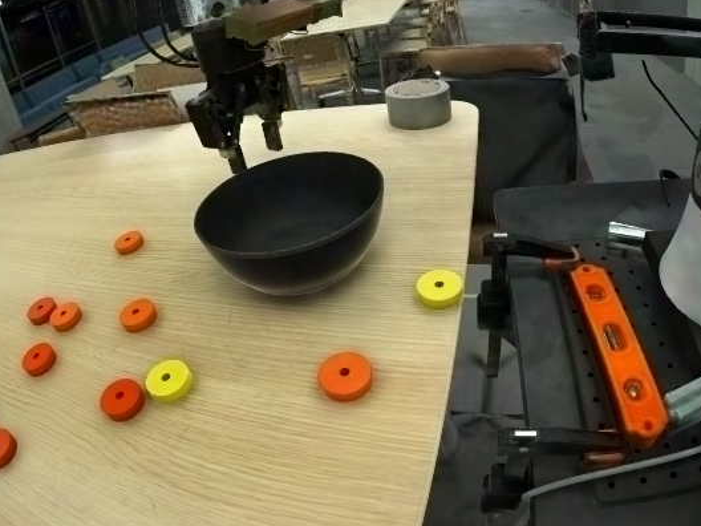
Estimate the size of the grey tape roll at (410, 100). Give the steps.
True size ≈ 9.3 cm
Edge pixels: (387, 107), (451, 101)
Apparent size = √((451 - 387)² + (107 - 101)²) = 64 px
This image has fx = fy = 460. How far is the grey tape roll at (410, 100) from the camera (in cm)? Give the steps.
Distance = focal length · true size / apparent size = 460 · 9.3 / 64 = 66.8 cm
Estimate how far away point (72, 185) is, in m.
0.752
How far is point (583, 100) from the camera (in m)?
0.863
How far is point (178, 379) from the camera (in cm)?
31.2
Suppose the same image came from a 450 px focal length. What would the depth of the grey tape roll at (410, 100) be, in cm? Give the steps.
Distance = focal length · true size / apparent size = 450 · 9.3 / 64 = 65.4 cm
